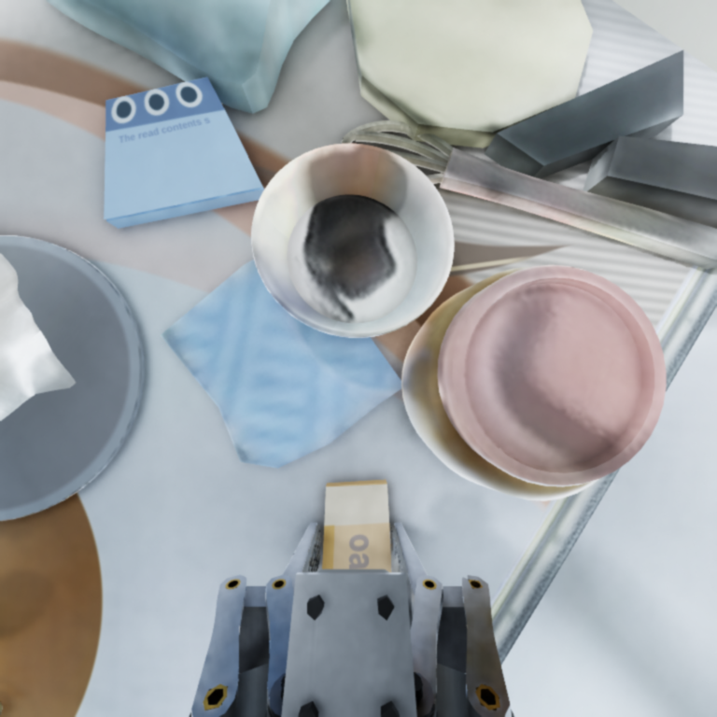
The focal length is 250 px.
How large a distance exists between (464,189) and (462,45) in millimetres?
102

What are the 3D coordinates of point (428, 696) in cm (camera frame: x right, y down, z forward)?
(1.9, 9.2, 6.8)

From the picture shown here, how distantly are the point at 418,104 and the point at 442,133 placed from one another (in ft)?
0.083

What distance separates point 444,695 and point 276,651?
0.172ft

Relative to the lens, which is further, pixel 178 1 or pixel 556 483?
pixel 178 1

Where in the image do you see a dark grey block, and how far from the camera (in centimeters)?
[538,137], 17.1 centimeters

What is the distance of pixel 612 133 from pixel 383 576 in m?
0.294

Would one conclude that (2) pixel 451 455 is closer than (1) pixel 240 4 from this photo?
Yes

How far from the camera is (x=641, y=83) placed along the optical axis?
176mm

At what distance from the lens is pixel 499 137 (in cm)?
17.2

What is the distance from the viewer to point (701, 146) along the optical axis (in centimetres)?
16.5

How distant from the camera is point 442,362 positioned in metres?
0.114

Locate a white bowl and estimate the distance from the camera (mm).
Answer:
[371, 218], 158 mm

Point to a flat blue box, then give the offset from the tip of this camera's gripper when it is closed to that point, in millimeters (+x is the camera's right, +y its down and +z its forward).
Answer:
(146, 172), offset (-141, -249, 0)

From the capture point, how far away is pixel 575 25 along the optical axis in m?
0.180

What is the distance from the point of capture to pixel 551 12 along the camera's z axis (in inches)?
7.10

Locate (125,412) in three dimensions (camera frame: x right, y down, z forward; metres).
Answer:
(-0.156, 0.036, 0.167)

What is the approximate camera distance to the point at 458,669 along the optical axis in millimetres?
100

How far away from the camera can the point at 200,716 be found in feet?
0.212
